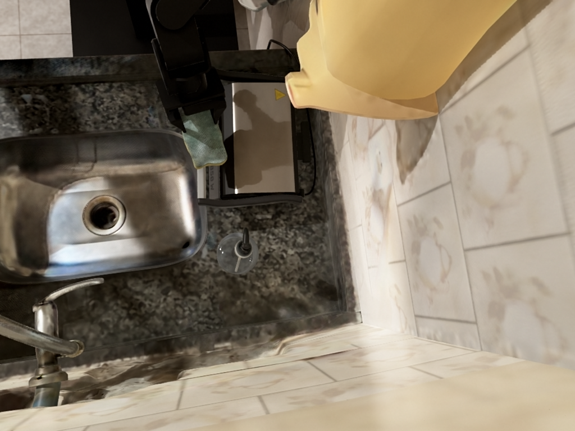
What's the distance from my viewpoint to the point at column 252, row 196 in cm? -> 94.8
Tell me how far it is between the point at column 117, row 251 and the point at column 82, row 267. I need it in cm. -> 8.2
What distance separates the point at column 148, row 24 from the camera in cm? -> 170.6
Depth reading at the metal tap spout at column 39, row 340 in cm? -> 57.1
